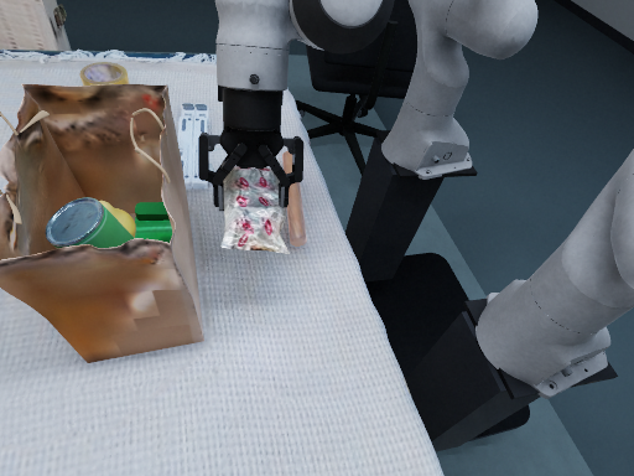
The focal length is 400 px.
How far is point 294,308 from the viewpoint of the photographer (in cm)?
66.2

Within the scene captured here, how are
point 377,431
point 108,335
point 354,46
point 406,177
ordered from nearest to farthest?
1. point 354,46
2. point 108,335
3. point 377,431
4. point 406,177

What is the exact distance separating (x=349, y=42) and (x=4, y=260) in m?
0.379

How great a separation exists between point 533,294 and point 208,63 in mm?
988

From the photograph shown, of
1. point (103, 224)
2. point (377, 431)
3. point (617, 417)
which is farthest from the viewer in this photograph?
point (617, 417)

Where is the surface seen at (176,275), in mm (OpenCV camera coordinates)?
(-154, 41, 442)

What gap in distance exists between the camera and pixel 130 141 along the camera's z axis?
631 millimetres

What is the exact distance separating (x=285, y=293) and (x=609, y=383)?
146.8cm

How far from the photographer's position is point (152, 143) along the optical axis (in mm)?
648

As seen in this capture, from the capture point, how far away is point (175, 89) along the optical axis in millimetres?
1012

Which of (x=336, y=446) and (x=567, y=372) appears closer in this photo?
(x=336, y=446)

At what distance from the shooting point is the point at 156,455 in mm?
499

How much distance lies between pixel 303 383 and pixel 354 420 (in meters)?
0.086

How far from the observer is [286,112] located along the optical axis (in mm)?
1023

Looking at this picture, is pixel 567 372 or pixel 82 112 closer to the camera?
pixel 82 112

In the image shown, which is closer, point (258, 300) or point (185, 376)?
point (185, 376)

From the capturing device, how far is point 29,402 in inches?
20.32

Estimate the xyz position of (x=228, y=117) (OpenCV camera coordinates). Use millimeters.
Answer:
(-110, -150, 502)

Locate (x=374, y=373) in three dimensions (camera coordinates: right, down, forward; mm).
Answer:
(87, 205, 610)

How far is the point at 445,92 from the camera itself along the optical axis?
31.66 inches

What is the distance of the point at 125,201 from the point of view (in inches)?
28.08

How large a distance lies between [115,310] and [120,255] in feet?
0.398

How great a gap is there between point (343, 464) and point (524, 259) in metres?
1.612
